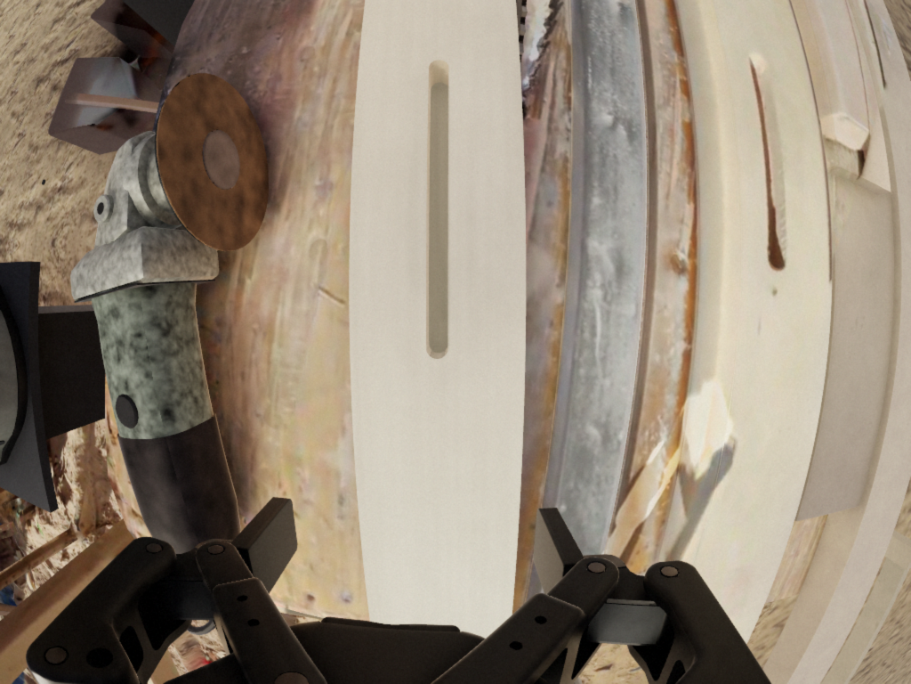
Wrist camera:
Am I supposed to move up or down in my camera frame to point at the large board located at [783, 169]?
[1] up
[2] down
1
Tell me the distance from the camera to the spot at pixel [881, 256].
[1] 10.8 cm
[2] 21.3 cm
2
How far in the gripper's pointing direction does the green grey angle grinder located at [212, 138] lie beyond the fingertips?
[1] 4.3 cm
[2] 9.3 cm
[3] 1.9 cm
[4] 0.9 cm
1
